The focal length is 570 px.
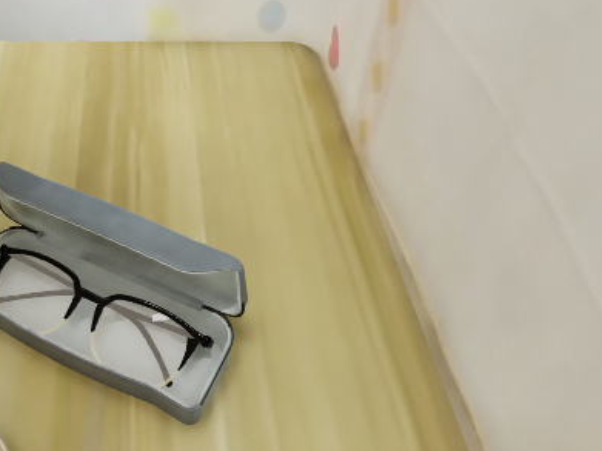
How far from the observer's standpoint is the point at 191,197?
420 mm

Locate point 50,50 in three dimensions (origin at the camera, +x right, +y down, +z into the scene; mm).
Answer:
(-237, -166, 521)

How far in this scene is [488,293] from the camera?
32.3 cm

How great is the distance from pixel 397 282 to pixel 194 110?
0.758ft

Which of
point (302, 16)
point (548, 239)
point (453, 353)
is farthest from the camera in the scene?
point (302, 16)

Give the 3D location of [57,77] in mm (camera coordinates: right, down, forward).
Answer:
(-218, -133, 494)

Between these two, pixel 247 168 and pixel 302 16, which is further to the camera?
pixel 302 16

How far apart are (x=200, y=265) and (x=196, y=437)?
0.10 m

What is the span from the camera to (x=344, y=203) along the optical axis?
44.2 centimetres

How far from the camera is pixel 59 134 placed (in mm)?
443

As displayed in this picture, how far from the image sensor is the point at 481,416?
35.0 cm

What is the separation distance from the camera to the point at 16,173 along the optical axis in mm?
290

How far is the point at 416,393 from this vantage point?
13.44 inches

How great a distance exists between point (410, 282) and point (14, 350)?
10.85 inches

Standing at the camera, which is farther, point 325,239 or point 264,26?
point 264,26

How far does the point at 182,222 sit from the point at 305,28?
10.88 inches

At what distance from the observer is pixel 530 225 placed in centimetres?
28.1
